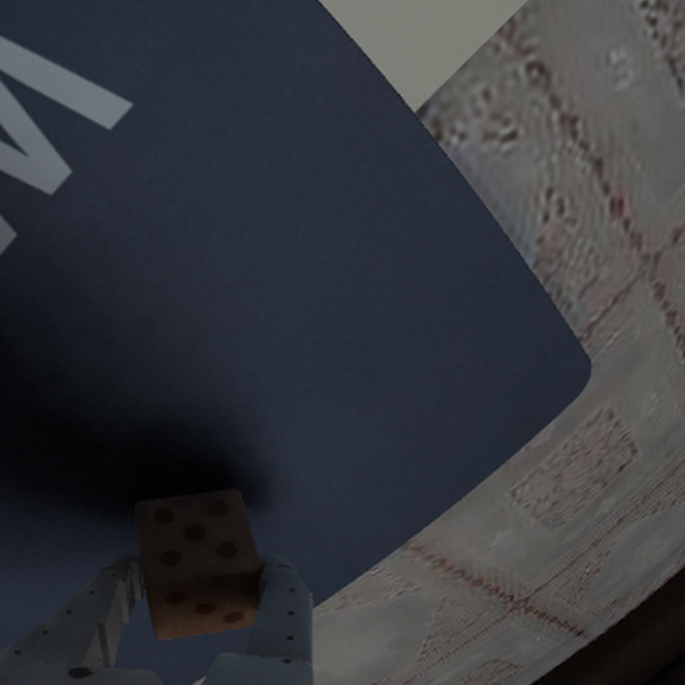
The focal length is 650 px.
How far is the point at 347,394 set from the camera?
18.6 cm

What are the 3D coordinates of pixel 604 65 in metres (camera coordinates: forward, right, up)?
(0.159, 0.075, 0.074)

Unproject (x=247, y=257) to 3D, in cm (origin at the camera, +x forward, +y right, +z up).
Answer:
(15.1, -2.2, 2.0)

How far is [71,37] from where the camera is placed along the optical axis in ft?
0.36

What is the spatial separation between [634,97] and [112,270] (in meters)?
0.15

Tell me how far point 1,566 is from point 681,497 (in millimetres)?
331

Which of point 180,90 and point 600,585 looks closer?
point 180,90

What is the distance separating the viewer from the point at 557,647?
386 mm

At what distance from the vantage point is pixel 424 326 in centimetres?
18.2

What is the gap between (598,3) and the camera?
0.15 meters

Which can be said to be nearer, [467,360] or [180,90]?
[180,90]

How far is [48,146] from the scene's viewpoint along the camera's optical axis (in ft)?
0.39

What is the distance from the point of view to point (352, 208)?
0.502ft

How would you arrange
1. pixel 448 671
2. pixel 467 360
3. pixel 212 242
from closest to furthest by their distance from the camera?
pixel 212 242
pixel 467 360
pixel 448 671

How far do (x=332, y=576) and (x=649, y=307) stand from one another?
0.501 ft

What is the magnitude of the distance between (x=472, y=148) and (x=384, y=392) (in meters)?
0.07

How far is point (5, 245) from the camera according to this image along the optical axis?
0.13 m
